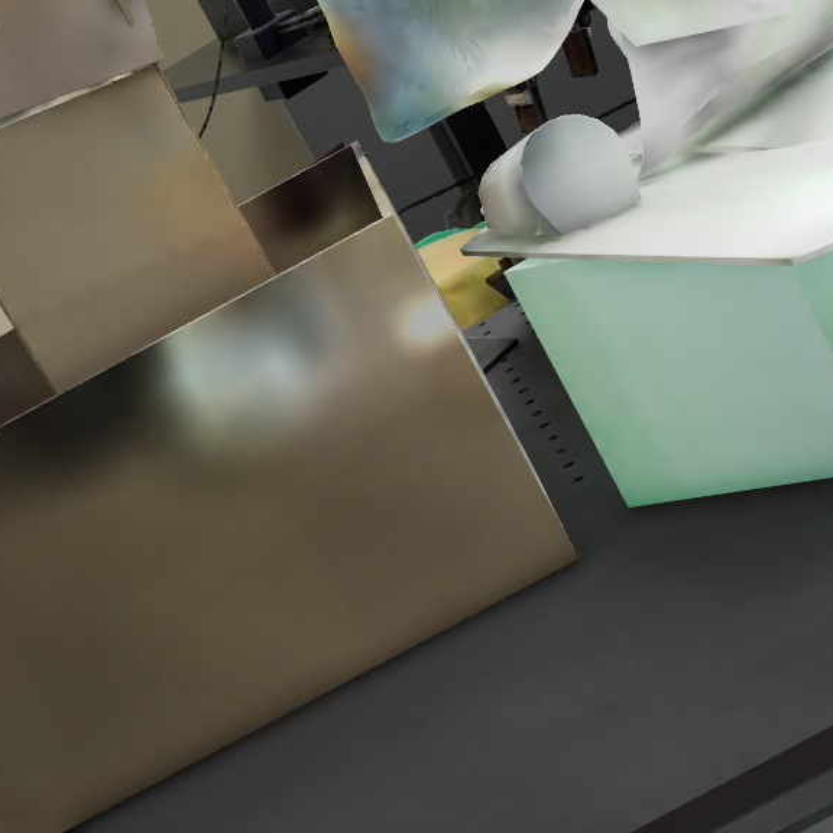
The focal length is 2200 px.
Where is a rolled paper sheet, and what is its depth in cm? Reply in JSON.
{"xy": [587, 185], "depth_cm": 92.7}
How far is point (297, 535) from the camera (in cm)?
92.2
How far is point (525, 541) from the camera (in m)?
0.930
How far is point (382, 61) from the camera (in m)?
0.957
